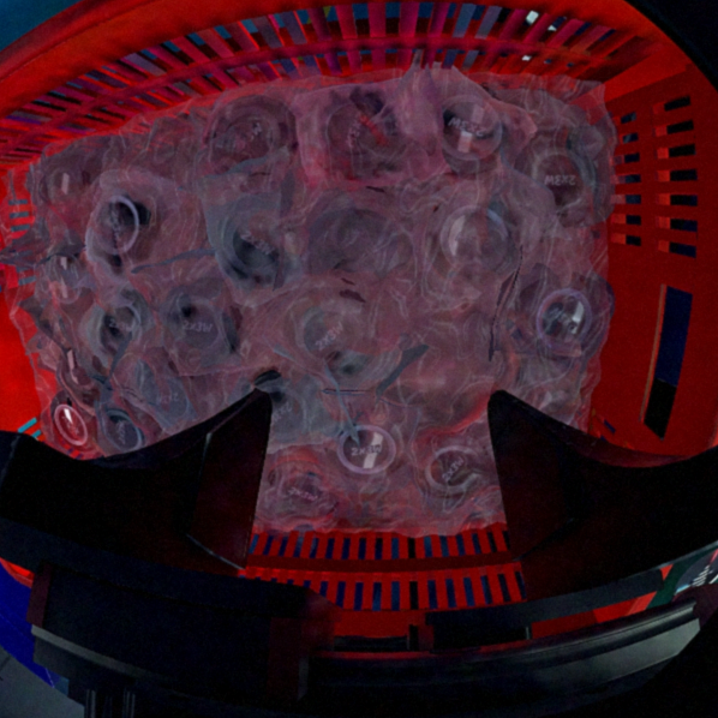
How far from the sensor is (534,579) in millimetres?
102

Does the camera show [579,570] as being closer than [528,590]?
Yes

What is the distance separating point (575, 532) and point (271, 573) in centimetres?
34.1

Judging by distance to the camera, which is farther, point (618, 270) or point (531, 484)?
point (618, 270)

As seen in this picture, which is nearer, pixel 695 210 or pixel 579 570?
pixel 579 570

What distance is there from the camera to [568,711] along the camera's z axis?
0.02m

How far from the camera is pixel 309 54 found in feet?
0.68

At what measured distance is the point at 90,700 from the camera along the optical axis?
0.083 ft

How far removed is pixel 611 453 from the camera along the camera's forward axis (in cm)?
7.7

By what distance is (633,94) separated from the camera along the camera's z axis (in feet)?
0.65

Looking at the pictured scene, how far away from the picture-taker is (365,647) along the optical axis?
89 mm

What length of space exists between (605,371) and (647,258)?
115 millimetres

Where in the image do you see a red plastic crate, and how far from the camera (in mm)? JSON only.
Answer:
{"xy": [381, 486], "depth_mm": 339}

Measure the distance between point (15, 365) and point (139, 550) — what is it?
1.497ft

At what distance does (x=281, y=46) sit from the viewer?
193 millimetres

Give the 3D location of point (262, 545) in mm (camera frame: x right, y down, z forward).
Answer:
(-102, 197, 376)

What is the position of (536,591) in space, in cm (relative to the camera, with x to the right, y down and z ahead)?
(5.5, 7.2, 10.0)

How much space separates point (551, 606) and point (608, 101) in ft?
1.17
